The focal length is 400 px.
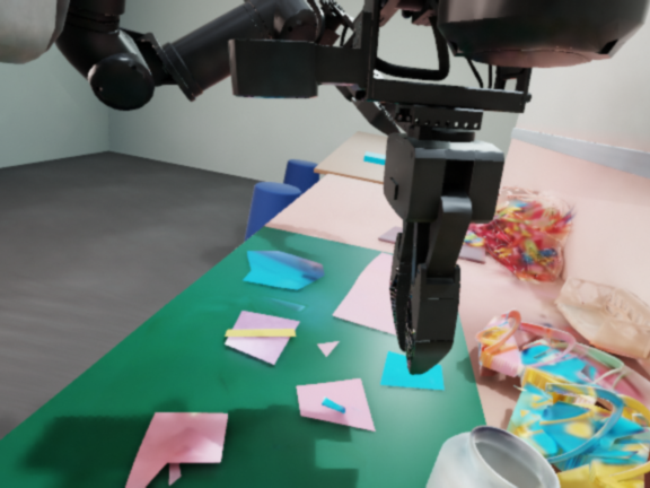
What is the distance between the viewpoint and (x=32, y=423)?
345 millimetres

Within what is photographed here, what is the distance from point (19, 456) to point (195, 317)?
219 mm

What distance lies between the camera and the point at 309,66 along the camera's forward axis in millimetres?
216

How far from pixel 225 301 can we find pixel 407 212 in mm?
394

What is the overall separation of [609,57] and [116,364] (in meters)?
0.46

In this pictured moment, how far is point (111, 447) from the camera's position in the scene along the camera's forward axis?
1.086 feet

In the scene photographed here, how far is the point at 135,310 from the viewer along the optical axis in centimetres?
184.7

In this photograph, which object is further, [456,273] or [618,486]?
[618,486]

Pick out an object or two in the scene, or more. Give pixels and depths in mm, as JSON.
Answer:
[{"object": "pink sheet", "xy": [274, 346], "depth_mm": 475}, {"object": "beige plastic basket", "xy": [614, 332], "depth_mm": 545}]

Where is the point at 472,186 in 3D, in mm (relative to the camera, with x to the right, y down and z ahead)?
(85, -33, 225)

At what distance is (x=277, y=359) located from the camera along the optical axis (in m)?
0.46

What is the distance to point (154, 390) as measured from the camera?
1.292 ft

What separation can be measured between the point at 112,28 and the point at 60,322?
1.52 metres

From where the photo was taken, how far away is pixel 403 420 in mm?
394

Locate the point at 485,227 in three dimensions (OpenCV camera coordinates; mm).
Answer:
(426, -43, 1022)

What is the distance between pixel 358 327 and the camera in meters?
0.55

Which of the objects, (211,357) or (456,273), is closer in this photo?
(456,273)

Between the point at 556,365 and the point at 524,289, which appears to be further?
the point at 524,289
